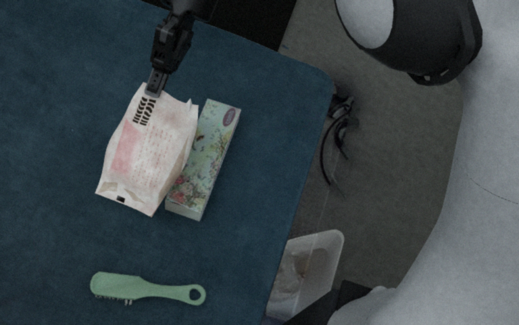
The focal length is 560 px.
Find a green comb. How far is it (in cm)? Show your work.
Location: (121, 282)
Endpoints: (90, 285), (204, 300)
Size in the image = √((204 - 90)² + (300 - 285)²) = 115 px
True size ≈ 16.6 cm
Distance from the camera = focal length × true size / size in the image = 560 × 16.6 / 115 = 80.8 cm
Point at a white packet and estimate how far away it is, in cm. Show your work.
Location: (163, 149)
Endpoints: (125, 205), (171, 96)
Size in the image = √((171 - 125)² + (205 - 96)²) = 118 px
True size ≈ 16.8 cm
Distance from the camera = focal length × true size / size in the image = 560 × 16.8 / 118 = 79.7 cm
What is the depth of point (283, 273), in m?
1.493
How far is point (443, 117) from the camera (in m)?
1.960
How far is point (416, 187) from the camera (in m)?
1.832
